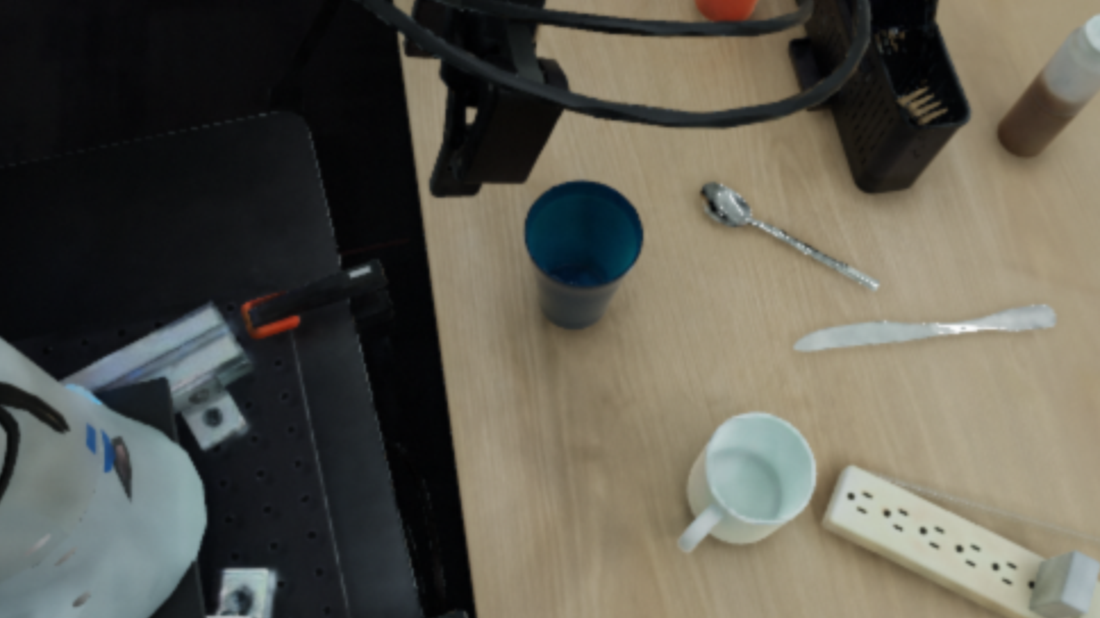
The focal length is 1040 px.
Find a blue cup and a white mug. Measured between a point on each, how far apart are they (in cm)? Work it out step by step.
Blue cup: at (582, 251), depth ~ 83.9 cm
White mug: at (751, 478), depth ~ 79.6 cm
Offset across the image ~ 21.9 cm
Depth offset = 83.9 - 79.6 = 4.3 cm
Distance = sqrt(offset across the image**2 + depth offset**2) = sqrt(21.9**2 + 4.3**2) = 22.3 cm
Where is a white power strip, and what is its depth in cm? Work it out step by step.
Position in the image: (996, 582)
Edges: (987, 608), (1018, 545)
Span in the image = sqrt((1018 - 987)**2 + (608 - 545)**2) = 70 px
Actual span ~ 5.2 cm
Depth = focal length * actual span / span in the image = 1040 * 5.2 / 70 = 77.3 cm
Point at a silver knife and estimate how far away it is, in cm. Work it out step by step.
Position in the image: (1001, 321)
Edges: (800, 339), (1054, 315)
Span in the image = sqrt((1054 - 800)**2 + (339 - 315)**2) = 255 px
Actual span ~ 22.3 cm
Depth = focal length * actual span / span in the image = 1040 * 22.3 / 255 = 90.9 cm
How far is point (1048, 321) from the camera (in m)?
0.877
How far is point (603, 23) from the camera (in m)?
0.290
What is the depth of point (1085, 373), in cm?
86.2
